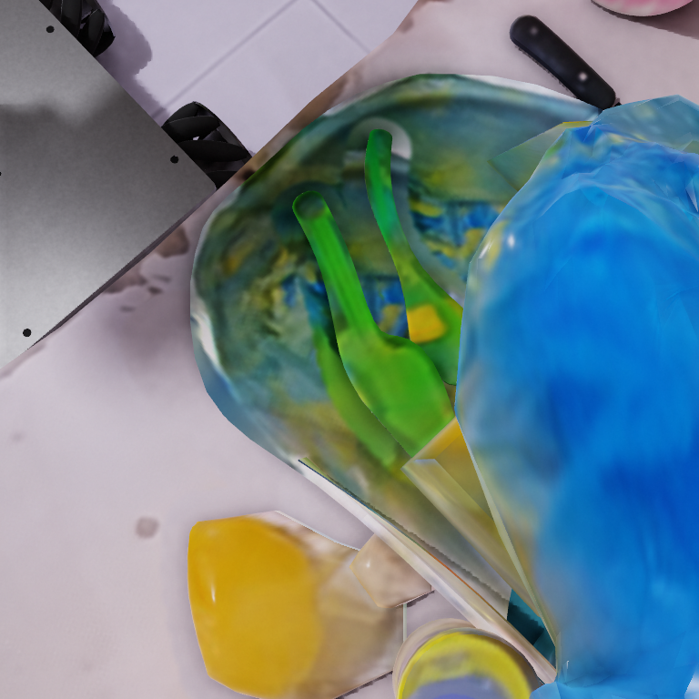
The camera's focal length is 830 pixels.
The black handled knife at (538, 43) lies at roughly 23 inches from the camera.
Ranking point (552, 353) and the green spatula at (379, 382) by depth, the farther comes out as the green spatula at (379, 382).
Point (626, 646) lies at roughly 15 inches from the camera.
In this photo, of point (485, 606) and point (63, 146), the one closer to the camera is point (485, 606).
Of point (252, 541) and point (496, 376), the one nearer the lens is point (496, 376).
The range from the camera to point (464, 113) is 22 inches.
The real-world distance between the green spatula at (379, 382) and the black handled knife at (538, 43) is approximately 11 inches.
